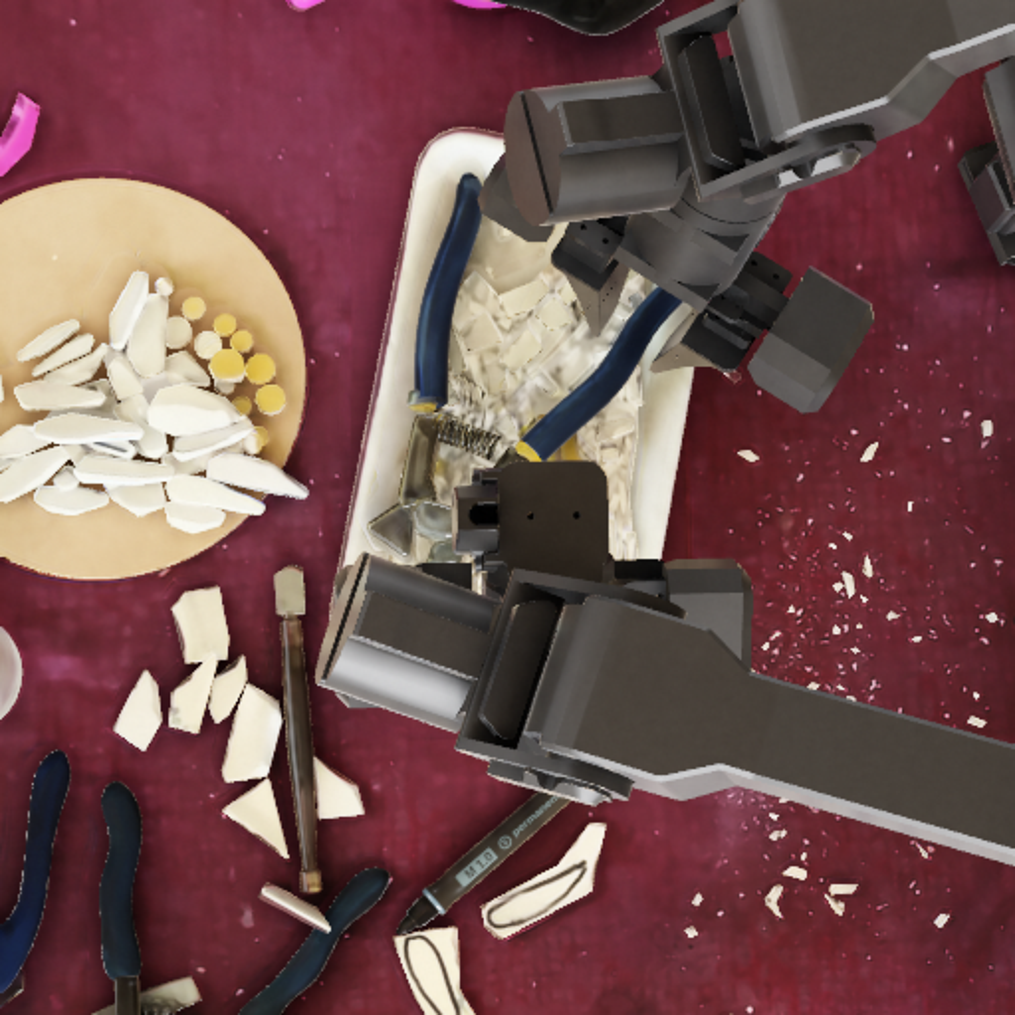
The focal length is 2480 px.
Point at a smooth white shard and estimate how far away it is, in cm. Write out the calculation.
Pixel: (181, 413)
Edge pixels: (149, 410), (235, 410)
Span in the image = 235 - 149 = 86 px
Physical span: about 4.3 cm
Depth = focal length * physical span / span in the image = 2480 * 4.3 / 86 = 124.0 cm
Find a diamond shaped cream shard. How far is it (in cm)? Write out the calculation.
Pixel: (133, 726)
Edge pixels: (128, 740), (157, 686)
Span in the image = sqrt((157 - 128)^2 + (740 - 686)^2) = 61 px
Physical span: about 3.0 cm
Depth = focal length * physical span / span in the image = 2480 * 3.0 / 61 = 122.0 cm
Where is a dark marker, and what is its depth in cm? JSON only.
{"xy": [460, 879], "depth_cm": 121.1}
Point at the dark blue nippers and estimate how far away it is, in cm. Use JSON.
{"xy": [119, 895], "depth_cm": 120.2}
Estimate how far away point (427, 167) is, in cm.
126.9
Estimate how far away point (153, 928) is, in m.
1.21
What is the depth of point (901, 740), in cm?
90.5
